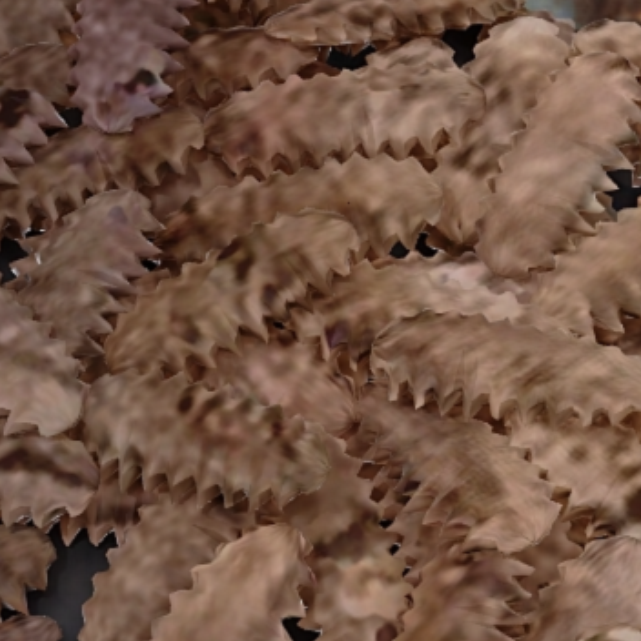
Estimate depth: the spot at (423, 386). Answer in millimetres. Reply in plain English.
Relative to the camera, the spot at (423, 386) sits at a depth of 569 mm.

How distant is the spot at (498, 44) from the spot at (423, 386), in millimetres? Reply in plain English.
Going straight from the spot at (423, 386) to the spot at (498, 44) covers 70 mm.

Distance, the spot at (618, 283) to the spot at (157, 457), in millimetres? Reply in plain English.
The Euclidean distance from the spot at (618, 283) to the spot at (157, 457) measures 75 mm.

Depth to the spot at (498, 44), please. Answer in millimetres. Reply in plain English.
The photo places the spot at (498, 44) at a depth of 613 mm.

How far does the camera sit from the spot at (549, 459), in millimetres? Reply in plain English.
The camera depth at the spot at (549, 459) is 563 mm.

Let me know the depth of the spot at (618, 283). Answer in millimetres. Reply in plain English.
From where the picture was taken, the spot at (618, 283) is about 585 mm away.

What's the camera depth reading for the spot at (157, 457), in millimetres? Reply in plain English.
From the viewpoint of this photo, the spot at (157, 457) is 564 mm away.

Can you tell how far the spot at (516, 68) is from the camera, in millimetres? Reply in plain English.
Measured from the camera, the spot at (516, 68) is 610 mm away.

